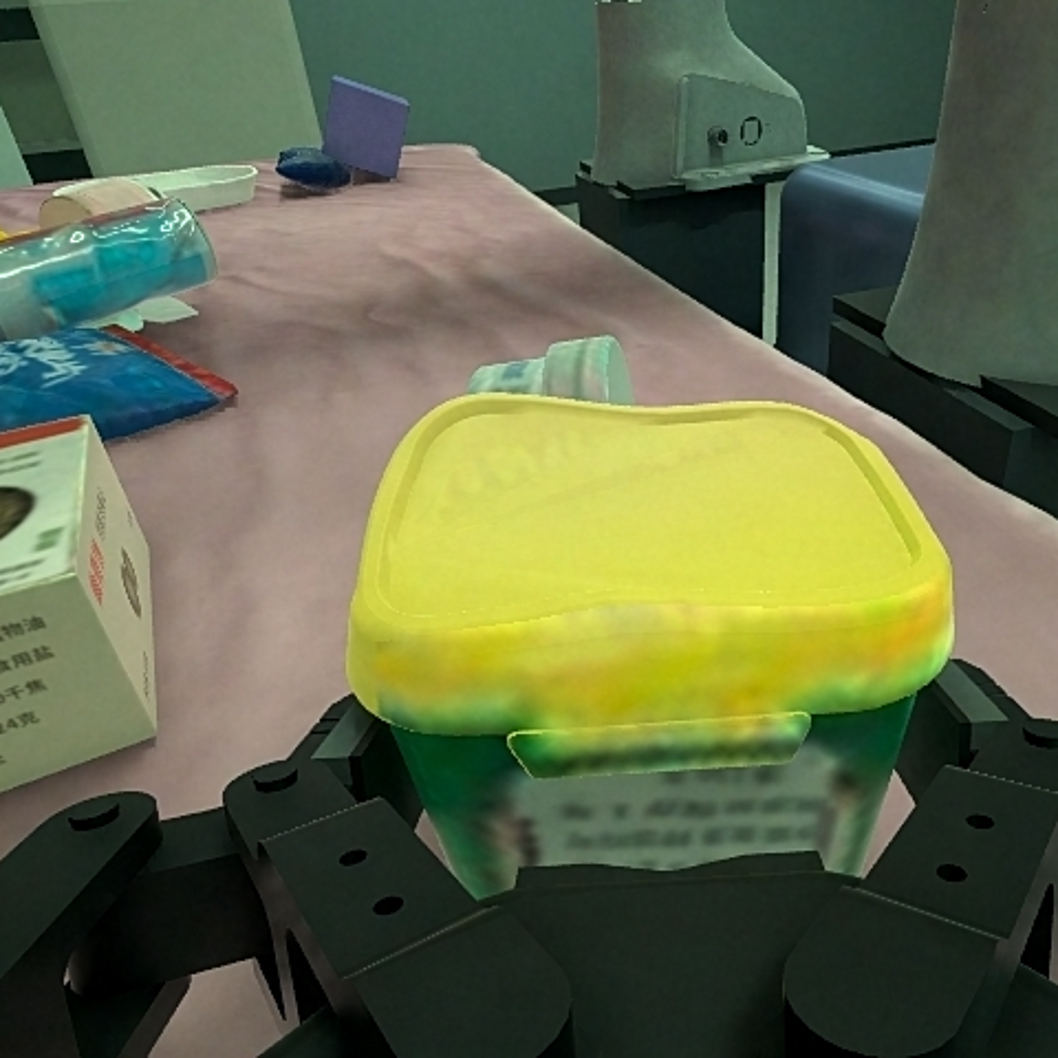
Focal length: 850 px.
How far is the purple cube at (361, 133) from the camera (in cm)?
77.7
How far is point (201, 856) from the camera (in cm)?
9.8
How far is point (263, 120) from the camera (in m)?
1.488
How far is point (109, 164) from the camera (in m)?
1.431
